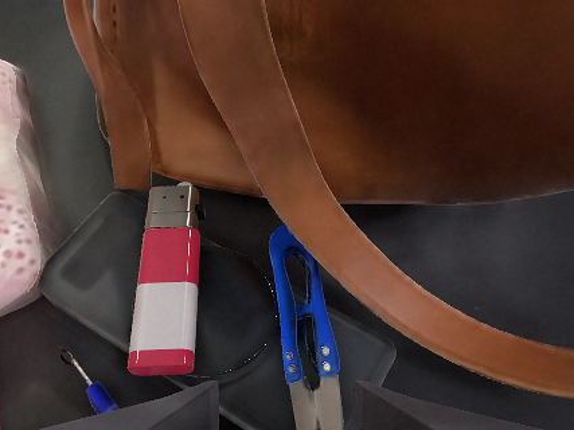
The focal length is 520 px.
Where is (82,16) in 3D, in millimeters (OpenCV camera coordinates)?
(-77, -75, 196)

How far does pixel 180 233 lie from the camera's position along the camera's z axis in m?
0.210

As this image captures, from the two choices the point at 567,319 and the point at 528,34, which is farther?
the point at 567,319

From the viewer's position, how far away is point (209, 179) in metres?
0.266

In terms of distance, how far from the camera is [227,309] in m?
0.203

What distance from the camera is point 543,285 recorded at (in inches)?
9.53

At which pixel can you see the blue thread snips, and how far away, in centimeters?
(309, 405), 18.3 centimeters

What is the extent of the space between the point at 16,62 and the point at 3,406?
21.3 centimetres

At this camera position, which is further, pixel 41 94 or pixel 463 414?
pixel 41 94

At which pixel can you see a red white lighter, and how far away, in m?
(175, 343), 0.185 m

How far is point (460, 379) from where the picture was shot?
21.8 cm

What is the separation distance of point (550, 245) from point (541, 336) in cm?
4.9

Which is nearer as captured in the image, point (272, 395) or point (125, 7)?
point (272, 395)

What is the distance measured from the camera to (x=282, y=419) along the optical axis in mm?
182

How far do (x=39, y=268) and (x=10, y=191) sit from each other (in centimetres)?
3.6

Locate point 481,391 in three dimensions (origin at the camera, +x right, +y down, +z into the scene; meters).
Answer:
(0.080, 0.073, 0.216)

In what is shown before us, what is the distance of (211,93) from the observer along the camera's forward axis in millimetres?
124

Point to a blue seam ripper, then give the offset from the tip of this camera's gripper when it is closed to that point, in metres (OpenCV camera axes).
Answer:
(105, 405), offset (-0.071, 0.024, 0.062)

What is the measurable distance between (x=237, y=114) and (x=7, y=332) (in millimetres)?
166

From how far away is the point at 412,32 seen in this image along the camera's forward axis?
153mm
